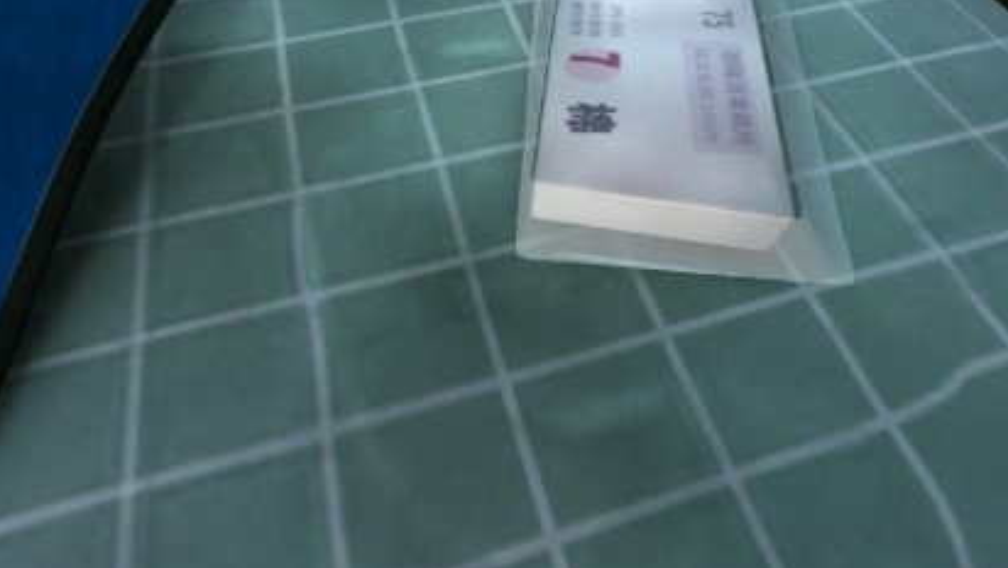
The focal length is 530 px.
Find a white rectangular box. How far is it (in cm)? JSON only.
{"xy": [652, 121], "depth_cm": 16.5}
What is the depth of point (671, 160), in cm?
15.7
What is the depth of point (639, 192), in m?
0.151
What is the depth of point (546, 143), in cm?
16.0
